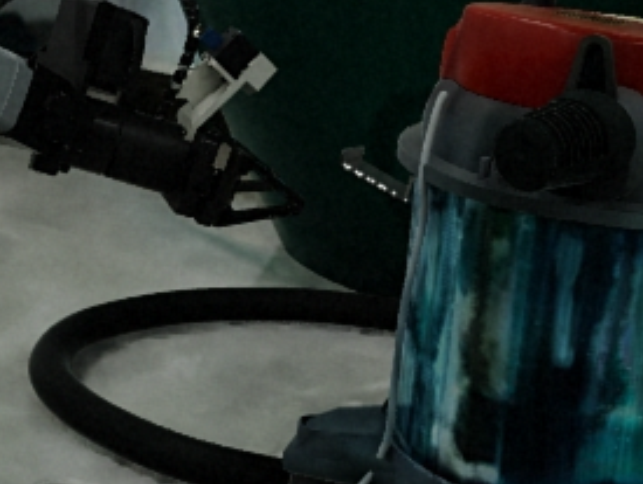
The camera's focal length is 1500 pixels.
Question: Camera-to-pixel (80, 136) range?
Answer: The camera depth at pixel (80, 136) is 1.11 m.

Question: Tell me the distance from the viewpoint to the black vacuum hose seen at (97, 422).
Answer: The range from the camera to the black vacuum hose seen at (97, 422) is 1.32 m.

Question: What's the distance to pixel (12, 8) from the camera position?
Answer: Seen from the camera, pixel (12, 8) lies at a depth of 2.41 m.

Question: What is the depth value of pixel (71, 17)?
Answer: Pixel (71, 17) has a depth from the camera of 1.14 m.

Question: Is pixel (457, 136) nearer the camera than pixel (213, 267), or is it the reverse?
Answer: Looking at pixel (457, 136) and pixel (213, 267), the camera sits closer to pixel (457, 136).

